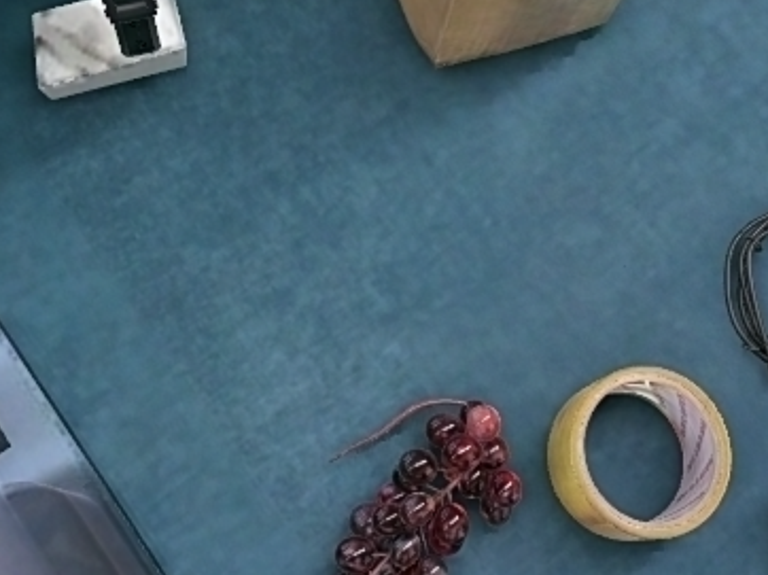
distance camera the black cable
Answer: Roughly 0.662 m.
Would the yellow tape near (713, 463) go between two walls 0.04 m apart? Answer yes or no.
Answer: No.
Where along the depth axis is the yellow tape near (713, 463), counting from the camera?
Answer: Roughly 0.575 m.
